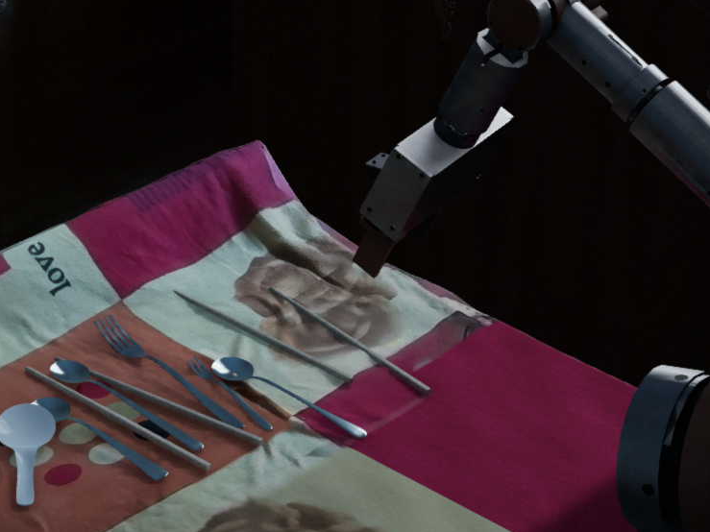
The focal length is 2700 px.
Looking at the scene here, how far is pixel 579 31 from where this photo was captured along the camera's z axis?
7.555 ft

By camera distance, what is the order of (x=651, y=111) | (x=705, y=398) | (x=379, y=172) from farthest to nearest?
1. (x=379, y=172)
2. (x=651, y=111)
3. (x=705, y=398)

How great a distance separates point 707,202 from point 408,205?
26.4cm

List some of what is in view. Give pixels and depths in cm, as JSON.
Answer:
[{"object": "white spoon", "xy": [30, 432], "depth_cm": 251.2}, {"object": "steel fork", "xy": [220, 412], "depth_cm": 254.8}, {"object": "chopstick", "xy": [389, 365], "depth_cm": 262.1}, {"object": "steel spoon", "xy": [56, 403], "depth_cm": 255.2}]

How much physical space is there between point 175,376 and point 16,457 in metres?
0.195

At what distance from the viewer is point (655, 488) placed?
1.324m

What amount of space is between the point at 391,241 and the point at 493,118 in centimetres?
14.4

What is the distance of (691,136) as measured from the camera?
2.267m

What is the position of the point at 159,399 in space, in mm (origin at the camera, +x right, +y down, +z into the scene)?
(-185, 127, 2560)

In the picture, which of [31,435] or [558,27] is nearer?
[558,27]

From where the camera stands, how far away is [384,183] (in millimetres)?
2371

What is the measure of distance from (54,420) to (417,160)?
442mm

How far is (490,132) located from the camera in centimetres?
241.5

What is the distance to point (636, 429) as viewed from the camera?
132.8cm

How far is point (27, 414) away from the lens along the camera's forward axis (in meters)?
2.525

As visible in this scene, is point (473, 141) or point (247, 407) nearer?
point (473, 141)

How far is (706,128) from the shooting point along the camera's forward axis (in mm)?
2270

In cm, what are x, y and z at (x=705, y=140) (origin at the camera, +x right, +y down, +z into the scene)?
(29.4, -10.5, 226.5)
